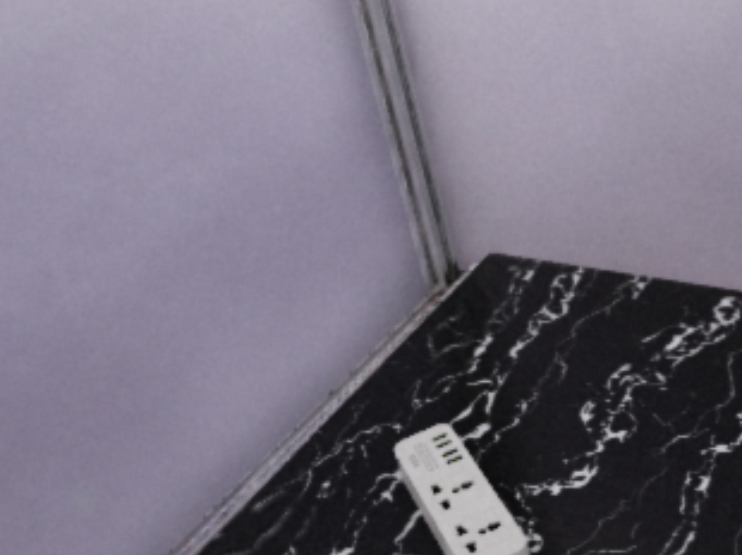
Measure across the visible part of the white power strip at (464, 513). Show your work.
True size ≈ 5.2 cm
Edge pixels: (433, 531), (496, 495)
Size in the image = √((496 - 433)² + (531 - 495)²) = 73 px
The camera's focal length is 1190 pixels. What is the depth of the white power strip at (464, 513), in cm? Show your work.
Depth = focal length · true size / size in the image = 1190 · 5.2 / 73 = 84.8 cm
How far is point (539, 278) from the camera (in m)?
1.157
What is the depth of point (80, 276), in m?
0.899
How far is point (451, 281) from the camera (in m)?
1.249
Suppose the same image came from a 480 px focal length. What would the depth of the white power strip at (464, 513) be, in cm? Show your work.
Depth = focal length · true size / size in the image = 480 · 5.2 / 73 = 34.2 cm
